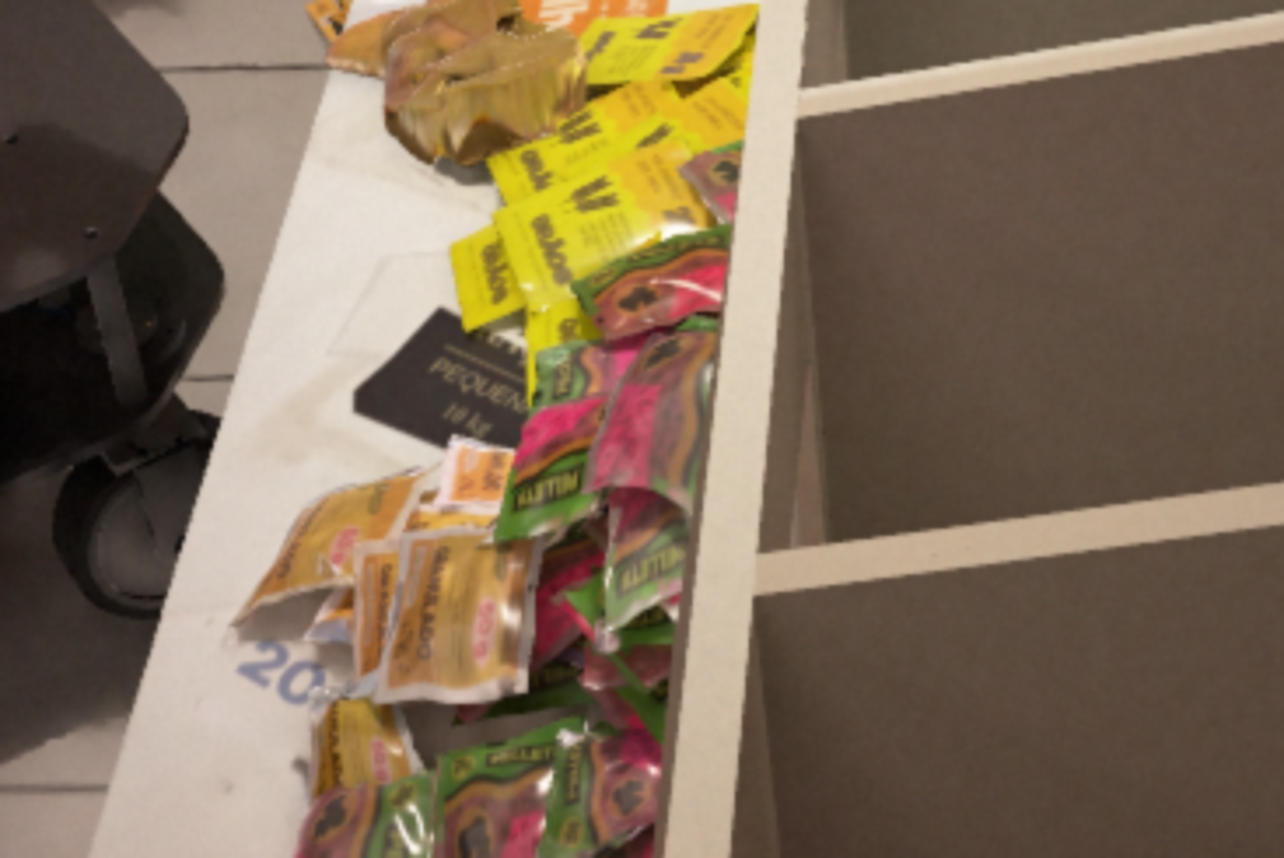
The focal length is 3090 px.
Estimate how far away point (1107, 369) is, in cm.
99.6
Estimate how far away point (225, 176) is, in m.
2.786
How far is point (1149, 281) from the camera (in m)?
0.974
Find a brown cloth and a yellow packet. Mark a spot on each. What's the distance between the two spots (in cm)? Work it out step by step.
Brown cloth: pixel (495, 68), depth ≈ 160.7 cm
Yellow packet: pixel (579, 243), depth ≈ 150.1 cm
Offset in the image plane ≈ 10.5 cm
Depth offset = 160.7 - 150.1 = 10.6 cm
Total distance = sqrt(offset in the image plane^2 + depth offset^2) = sqrt(10.5^2 + 10.6^2) = 14.9 cm
